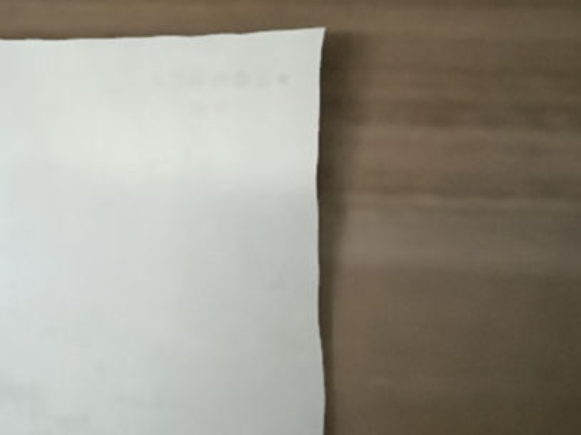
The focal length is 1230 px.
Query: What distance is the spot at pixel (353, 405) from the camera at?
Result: 8.3 in
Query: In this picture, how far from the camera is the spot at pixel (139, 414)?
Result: 8.1 in
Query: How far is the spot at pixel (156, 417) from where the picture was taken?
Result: 8.1 in
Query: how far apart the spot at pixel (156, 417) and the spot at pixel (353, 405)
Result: 1.3 in
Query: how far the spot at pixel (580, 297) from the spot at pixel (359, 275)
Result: 1.5 in
